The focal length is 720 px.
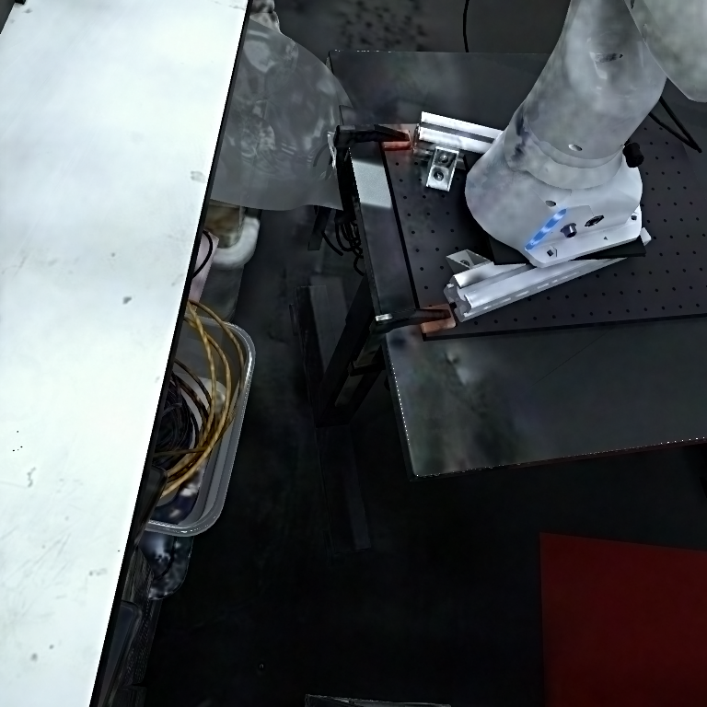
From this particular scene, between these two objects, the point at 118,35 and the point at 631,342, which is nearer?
the point at 118,35

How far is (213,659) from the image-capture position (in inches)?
53.44

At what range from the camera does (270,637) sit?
1.390 metres

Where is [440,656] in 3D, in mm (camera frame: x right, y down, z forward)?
(173, 602, 1431)

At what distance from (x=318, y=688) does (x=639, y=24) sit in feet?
4.051

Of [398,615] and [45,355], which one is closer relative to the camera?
[45,355]

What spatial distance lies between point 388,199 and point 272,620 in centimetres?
89.0

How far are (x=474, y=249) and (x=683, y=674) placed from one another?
1.139m

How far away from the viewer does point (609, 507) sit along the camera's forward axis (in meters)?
1.622

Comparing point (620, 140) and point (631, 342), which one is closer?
point (620, 140)

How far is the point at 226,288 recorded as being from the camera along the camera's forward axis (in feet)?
4.013

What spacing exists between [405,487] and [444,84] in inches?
33.98

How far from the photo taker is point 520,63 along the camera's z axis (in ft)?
3.445

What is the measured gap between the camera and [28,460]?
0.597 m

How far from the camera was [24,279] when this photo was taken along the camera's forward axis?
2.164 feet

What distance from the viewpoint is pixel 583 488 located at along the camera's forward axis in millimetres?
1629

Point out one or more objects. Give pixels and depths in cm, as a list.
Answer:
- clear tub [215, 485]: 88.6 cm
- coiled cables [169, 454]: 84.6 cm

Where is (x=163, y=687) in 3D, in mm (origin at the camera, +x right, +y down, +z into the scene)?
(-349, 613, 1325)
